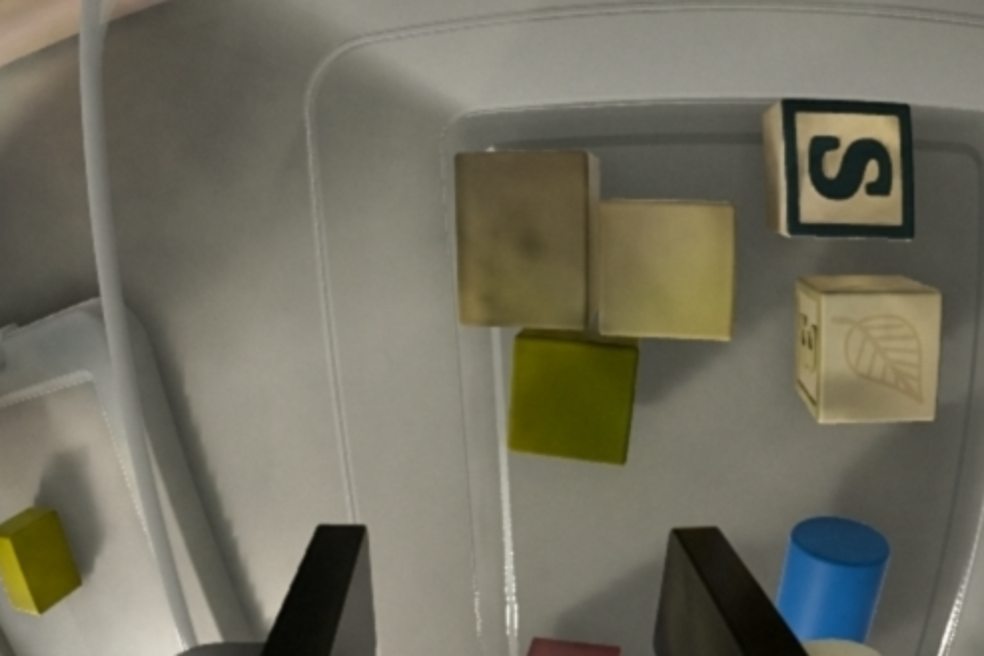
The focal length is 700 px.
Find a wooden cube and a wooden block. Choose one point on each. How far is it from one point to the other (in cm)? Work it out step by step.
Wooden cube: pixel (643, 258), depth: about 14.4 cm
Wooden block: pixel (505, 240), depth: about 15.1 cm
Difference across the image: about 3.0 cm
Depth difference = 15.1 - 14.4 = 0.7 cm
Total distance = sqrt(difference across the image^2 + depth difference^2) = sqrt(3.0^2 + 0.7^2) = 3.1 cm
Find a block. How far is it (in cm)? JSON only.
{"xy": [871, 172], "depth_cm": 12.5}
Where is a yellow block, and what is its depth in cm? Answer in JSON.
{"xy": [34, 553], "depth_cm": 24.7}
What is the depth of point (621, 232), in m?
0.143
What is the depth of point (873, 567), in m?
0.151
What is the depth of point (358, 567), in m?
0.087
